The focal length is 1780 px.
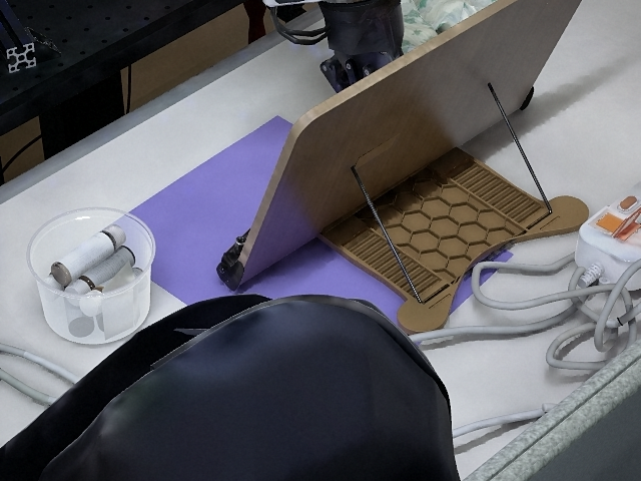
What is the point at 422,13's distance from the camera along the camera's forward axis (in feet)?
6.500

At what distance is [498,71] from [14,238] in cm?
49.6

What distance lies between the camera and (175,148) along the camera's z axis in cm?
182.8

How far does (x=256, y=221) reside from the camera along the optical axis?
1.581 metres

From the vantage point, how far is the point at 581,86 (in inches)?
74.91

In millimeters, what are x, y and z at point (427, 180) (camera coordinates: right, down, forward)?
(107, -60, 1781)

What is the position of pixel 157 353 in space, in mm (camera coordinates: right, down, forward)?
(-94, 65, 1027)

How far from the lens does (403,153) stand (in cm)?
170.7

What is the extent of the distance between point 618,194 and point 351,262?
0.287 metres

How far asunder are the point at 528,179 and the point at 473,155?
0.065m

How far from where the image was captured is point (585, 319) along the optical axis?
1648mm

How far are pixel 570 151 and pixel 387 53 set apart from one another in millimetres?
275

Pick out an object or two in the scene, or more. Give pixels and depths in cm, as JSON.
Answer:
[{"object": "small bottle", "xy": [95, 248], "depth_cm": 162.3}, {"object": "clear tub", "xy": [122, 311], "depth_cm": 159.9}, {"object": "light grey cable", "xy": [619, 287], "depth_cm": 152.9}]

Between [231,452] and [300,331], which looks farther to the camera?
[300,331]

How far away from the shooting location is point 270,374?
0.974 meters

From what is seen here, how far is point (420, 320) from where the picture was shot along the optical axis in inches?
64.25

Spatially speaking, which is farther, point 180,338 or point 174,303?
point 174,303

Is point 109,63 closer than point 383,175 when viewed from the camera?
No
